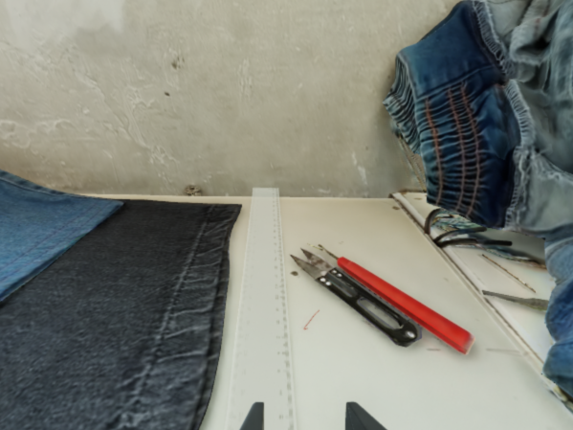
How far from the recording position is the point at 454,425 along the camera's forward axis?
0.12 metres

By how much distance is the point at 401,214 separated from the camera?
0.29 metres

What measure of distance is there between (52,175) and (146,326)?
0.928ft

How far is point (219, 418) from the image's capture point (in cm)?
11.0

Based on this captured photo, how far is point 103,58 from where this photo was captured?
233mm

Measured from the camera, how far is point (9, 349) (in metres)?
0.12

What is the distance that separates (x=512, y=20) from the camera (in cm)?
21.3

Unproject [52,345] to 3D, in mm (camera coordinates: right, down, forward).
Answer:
(-136, 76, 126)

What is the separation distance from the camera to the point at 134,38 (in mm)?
228

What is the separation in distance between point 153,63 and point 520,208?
342 millimetres

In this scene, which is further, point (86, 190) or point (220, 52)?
point (86, 190)

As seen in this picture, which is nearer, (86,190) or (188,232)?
(188,232)

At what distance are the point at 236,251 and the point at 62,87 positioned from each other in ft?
0.83

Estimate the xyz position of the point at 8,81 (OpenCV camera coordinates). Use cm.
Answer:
(-28.8, -13.6, 23.5)

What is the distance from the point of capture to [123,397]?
0.11 m

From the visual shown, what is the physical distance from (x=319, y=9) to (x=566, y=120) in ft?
0.67

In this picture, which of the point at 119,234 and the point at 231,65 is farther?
the point at 231,65
